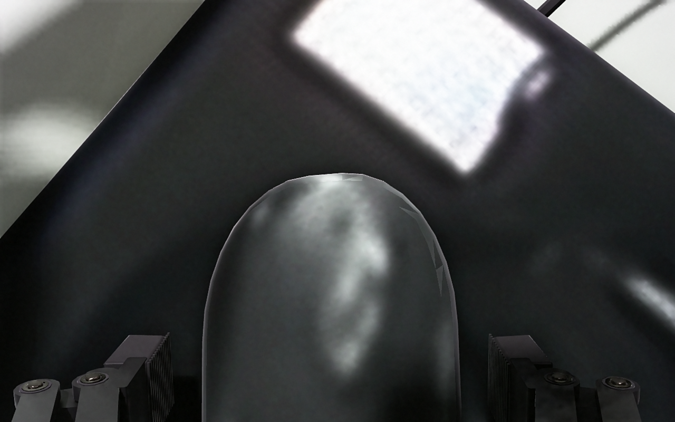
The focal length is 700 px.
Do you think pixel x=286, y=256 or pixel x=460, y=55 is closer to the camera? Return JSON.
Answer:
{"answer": "pixel x=286, y=256"}
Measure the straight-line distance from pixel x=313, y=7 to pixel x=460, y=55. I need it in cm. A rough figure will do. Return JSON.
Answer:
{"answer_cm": 4}
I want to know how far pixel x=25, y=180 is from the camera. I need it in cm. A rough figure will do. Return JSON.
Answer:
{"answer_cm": 23}
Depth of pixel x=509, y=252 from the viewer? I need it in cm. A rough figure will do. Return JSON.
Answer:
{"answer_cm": 18}
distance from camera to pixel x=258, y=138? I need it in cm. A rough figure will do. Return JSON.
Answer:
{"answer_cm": 18}
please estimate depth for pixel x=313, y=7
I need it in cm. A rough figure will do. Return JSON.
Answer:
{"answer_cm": 19}
